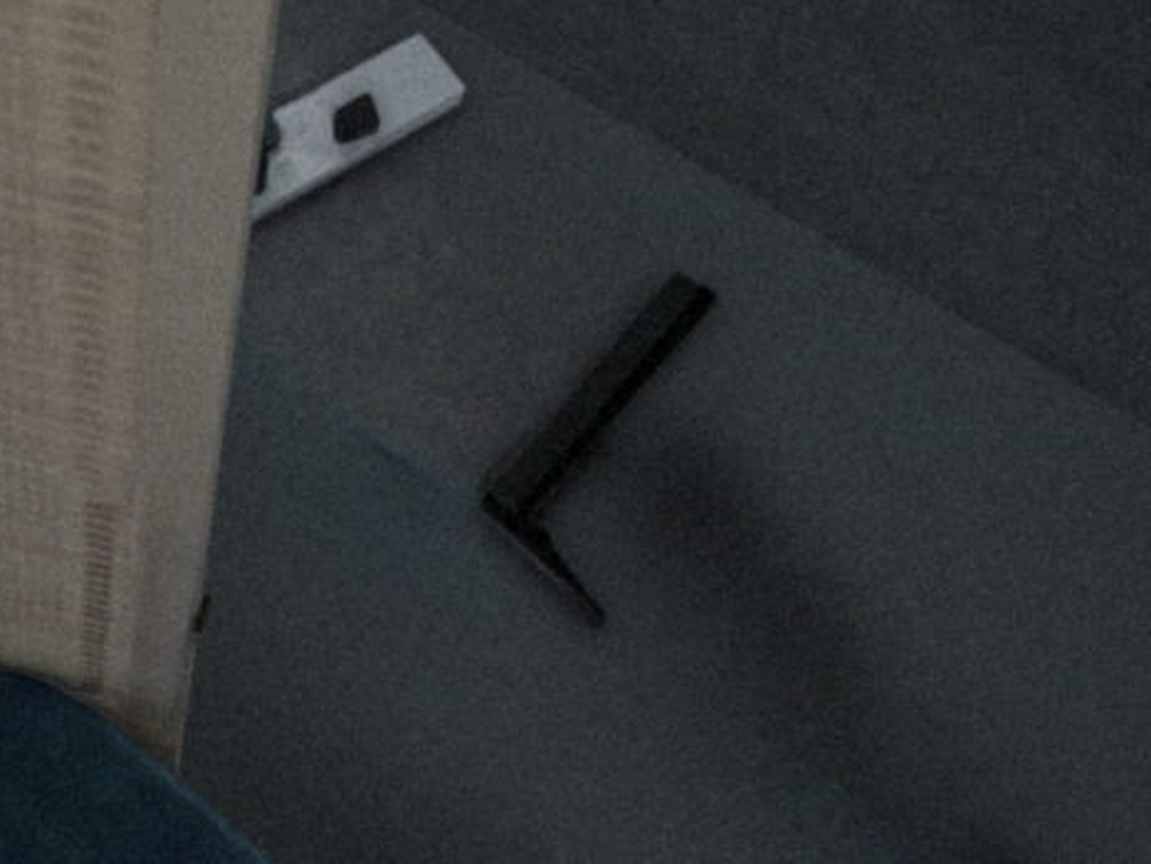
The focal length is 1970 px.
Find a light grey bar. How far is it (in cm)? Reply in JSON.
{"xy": [408, 95], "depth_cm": 209.5}
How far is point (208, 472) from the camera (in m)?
0.77
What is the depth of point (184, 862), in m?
0.99
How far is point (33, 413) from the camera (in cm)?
76.2
